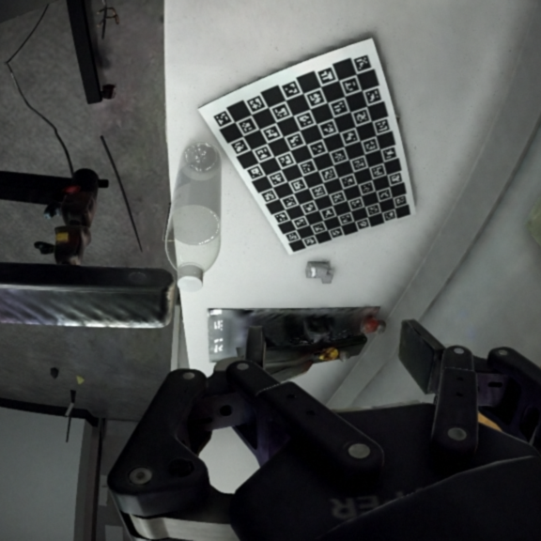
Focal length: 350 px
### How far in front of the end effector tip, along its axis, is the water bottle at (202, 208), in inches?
The water bottle at (202, 208) is 11.2 inches ahead.

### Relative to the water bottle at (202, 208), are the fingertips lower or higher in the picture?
The fingertips are lower in the picture.

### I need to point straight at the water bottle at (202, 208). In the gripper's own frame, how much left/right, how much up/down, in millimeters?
Shift 108 millimeters left and 44 millimeters up.

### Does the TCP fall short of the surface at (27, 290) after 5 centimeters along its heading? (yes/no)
No.

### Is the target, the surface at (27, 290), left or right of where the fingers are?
Should be left.

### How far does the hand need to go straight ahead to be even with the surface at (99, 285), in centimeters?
5.3 centimeters.

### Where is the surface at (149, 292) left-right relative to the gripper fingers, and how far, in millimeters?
Looks like 111 millimeters left.

